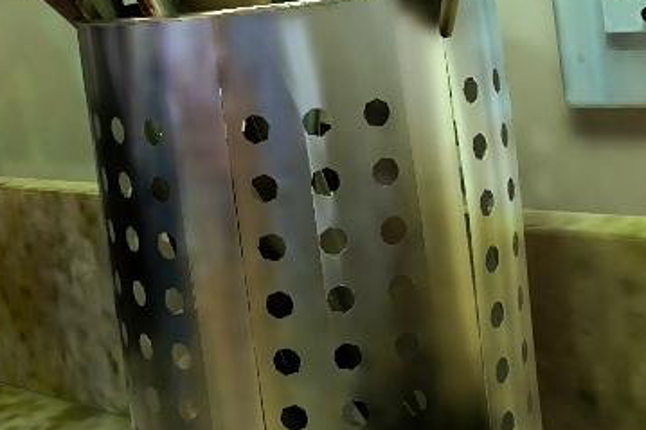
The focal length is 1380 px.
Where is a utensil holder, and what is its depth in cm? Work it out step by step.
Position in the image: (430, 297)
Endpoints: (106, 251), (521, 201)
Apparent size = sqrt((521 - 106)**2 + (251 - 201)**2) = 418 px
Real size ~ 11.4 cm
Depth = focal length * real size / apparent size = 1380 * 11.4 / 418 = 37.6 cm
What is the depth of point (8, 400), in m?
0.63
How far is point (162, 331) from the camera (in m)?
0.37
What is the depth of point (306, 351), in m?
0.35
